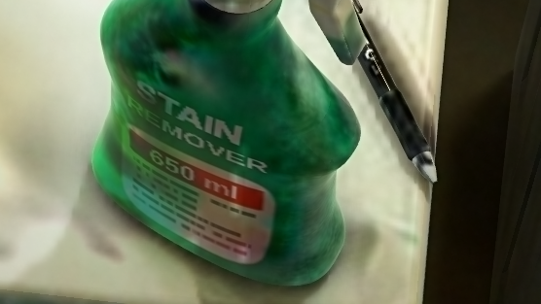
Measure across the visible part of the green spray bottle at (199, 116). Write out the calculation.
Real span: about 10.9 cm
Edge pixels: (111, 103), (358, 141)
Span in the image = sqrt((358 - 111)^2 + (141 - 103)^2) = 250 px
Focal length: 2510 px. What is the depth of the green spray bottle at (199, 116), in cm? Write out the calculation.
Distance = focal length * real span / span in the image = 2510 * 10.9 / 250 = 109.4 cm
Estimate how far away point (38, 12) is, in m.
1.18
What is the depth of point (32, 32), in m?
1.17
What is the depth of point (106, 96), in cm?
115.5
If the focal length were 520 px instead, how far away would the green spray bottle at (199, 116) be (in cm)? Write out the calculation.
Distance = focal length * real span / span in the image = 520 * 10.9 / 250 = 22.7 cm
